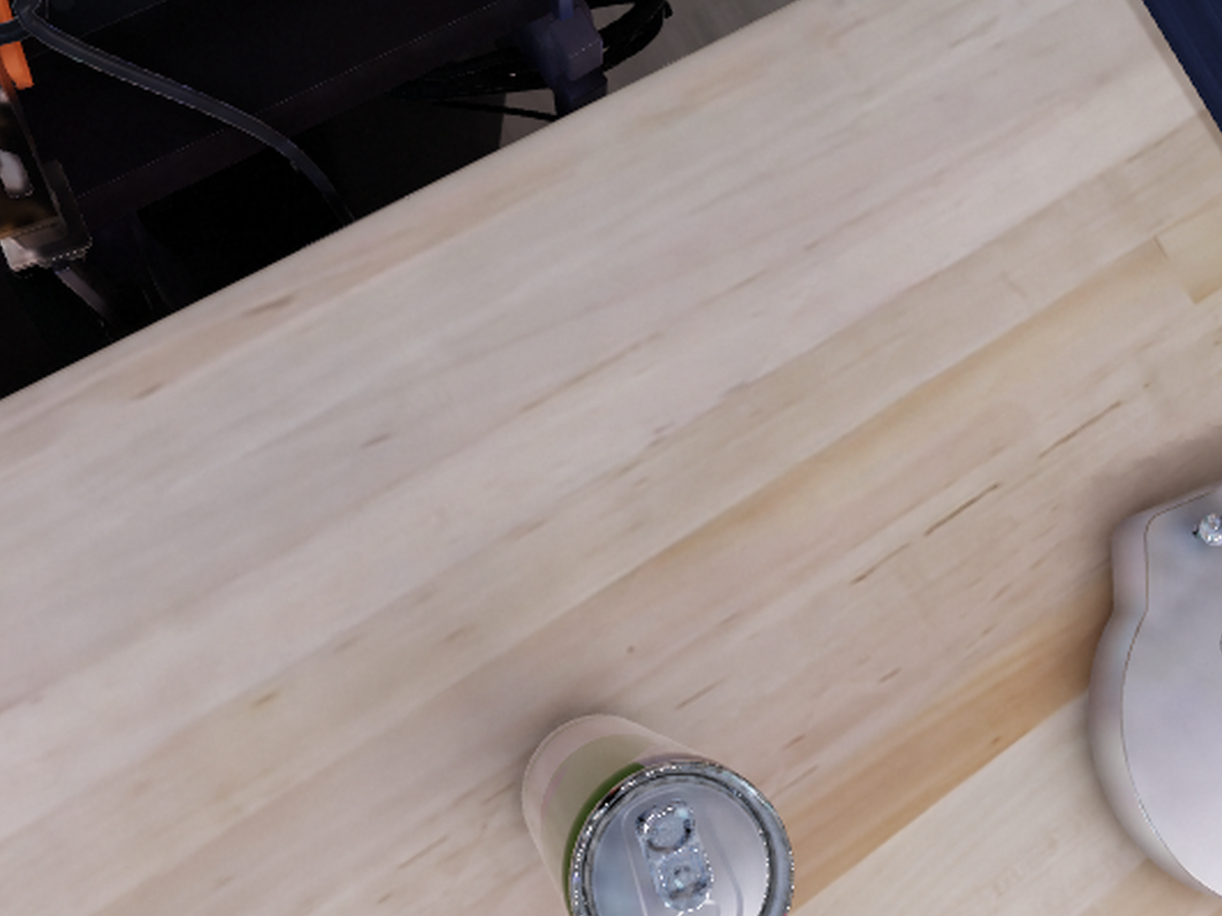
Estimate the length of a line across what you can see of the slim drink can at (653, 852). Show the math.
Actual size ≈ 5.2 cm
Endpoints: (559, 895), (768, 800)
Apparent size = √((768 - 559)² + (895 - 800)²) = 230 px
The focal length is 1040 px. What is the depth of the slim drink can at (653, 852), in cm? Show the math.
Distance from the camera = focal length · actual size / apparent size = 1040 · 5.2 / 230 = 23.5 cm
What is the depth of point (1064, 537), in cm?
41.4
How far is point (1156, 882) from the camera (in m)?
0.404
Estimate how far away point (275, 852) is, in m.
0.341
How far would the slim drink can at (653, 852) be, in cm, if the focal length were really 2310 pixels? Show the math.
Distance from the camera = focal length · actual size / apparent size = 2310 · 5.2 / 230 = 52.2 cm
